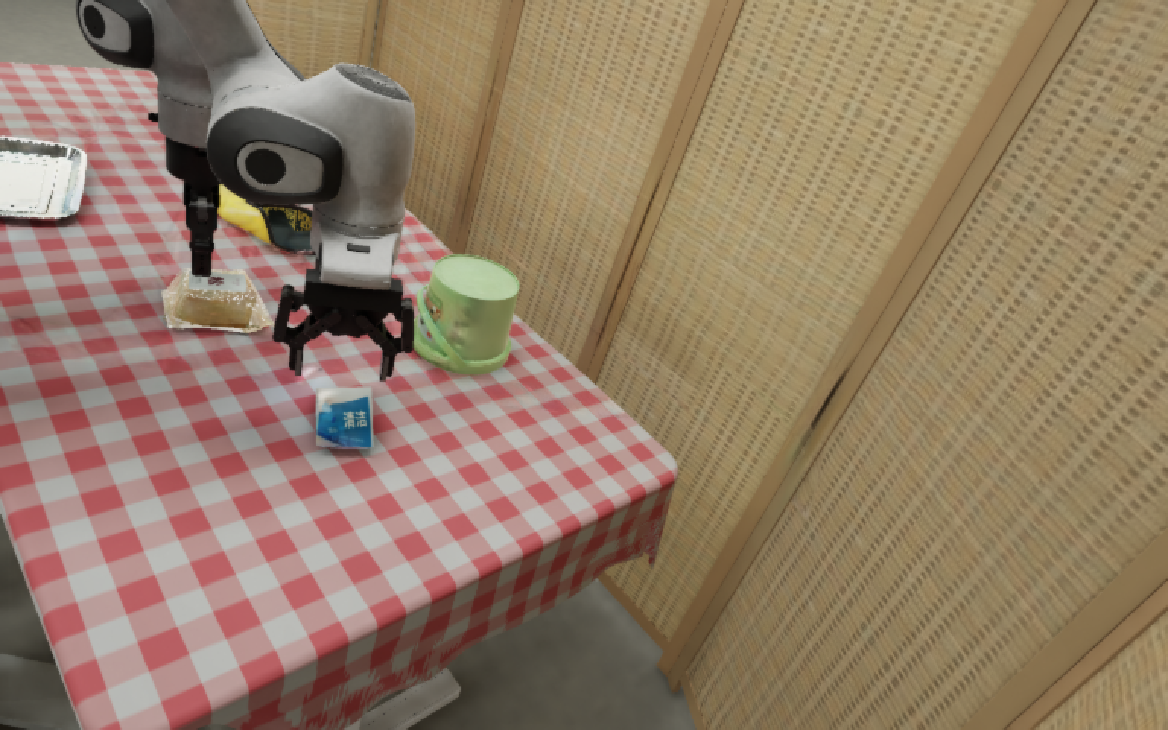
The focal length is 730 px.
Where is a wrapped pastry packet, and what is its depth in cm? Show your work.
Location: (190, 300)
Opposite edges: (162, 298), (262, 301)
Apparent span = √((262 - 162)² + (301 - 298)²) = 100 px
Actual span ≈ 12.9 cm
Distance from the camera = focal length · actual span / apparent span = 730 · 12.9 / 100 = 94.2 cm
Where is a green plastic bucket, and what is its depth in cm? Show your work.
Location: (460, 303)
Opposite edges: (416, 301), (512, 321)
Apparent span = √((512 - 416)² + (321 - 301)²) = 98 px
Actual span ≈ 13.5 cm
Distance from the camera = focal length · actual span / apparent span = 730 · 13.5 / 98 = 100.6 cm
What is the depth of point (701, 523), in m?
1.434
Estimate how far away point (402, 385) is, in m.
0.977
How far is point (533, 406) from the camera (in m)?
1.025
